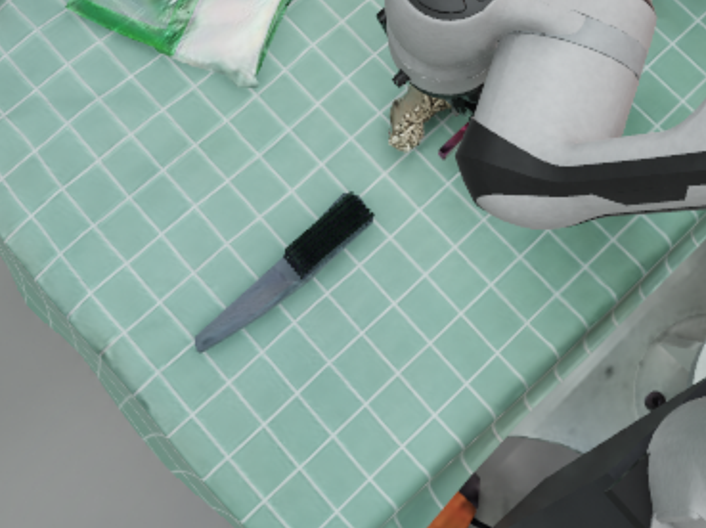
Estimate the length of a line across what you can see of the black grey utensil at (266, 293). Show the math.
Real size ≈ 19.8 cm
Edge pixels: (202, 353), (364, 203)
Apparent size = √((364 − 202)² + (353 − 203)²) = 221 px
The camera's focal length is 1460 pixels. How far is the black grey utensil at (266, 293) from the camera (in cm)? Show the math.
Depth = focal length × real size / apparent size = 1460 × 19.8 / 221 = 130.8 cm
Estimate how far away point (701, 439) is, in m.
1.185
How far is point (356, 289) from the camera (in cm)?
133.0
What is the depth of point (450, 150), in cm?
127.9
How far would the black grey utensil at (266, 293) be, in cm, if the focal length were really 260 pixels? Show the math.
Depth = focal length × real size / apparent size = 260 × 19.8 / 221 = 23.3 cm
